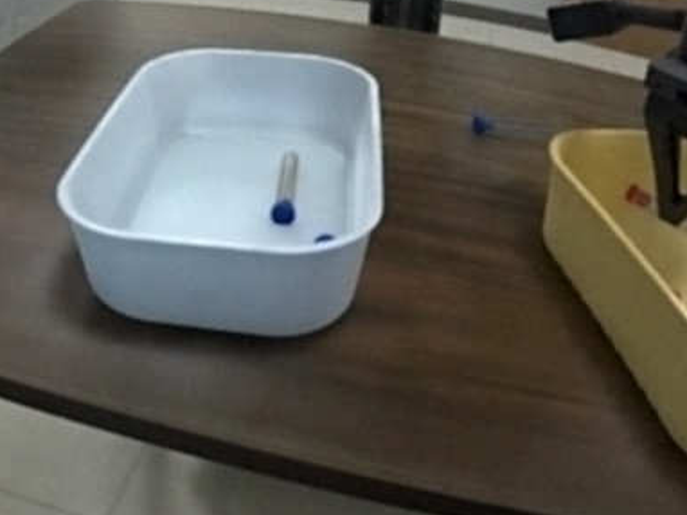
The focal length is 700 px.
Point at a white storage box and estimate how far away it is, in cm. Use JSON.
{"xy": [196, 139], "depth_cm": 51.4}
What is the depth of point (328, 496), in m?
1.141
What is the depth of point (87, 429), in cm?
124.5
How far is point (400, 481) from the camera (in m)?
0.289
